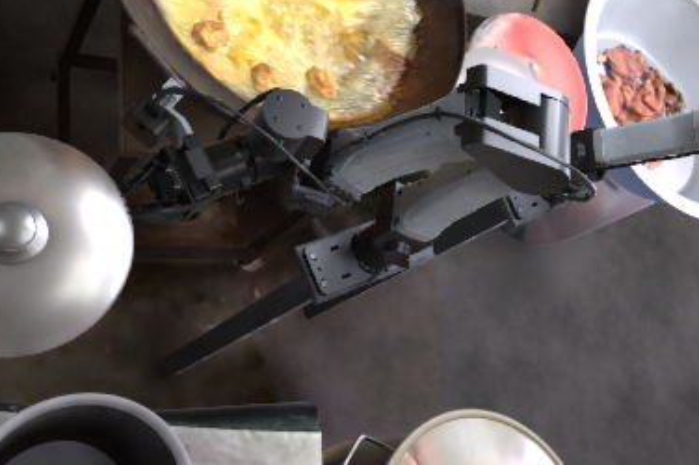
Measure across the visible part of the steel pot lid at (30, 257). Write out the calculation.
Physical size ~ 20.9 cm
Opposite edges: (30, 133), (30, 355)
Size in pixels = 355 - 133 = 222 px
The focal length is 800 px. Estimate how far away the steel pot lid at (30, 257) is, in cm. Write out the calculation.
Distance from the camera = focal length * physical size / size in pixels = 800 * 20.9 / 222 = 75.3 cm
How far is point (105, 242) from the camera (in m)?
0.757
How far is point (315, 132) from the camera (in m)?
0.817
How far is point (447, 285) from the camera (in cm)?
232.8
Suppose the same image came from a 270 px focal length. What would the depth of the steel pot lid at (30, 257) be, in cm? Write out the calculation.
Distance from the camera = focal length * physical size / size in pixels = 270 * 20.9 / 222 = 25.4 cm
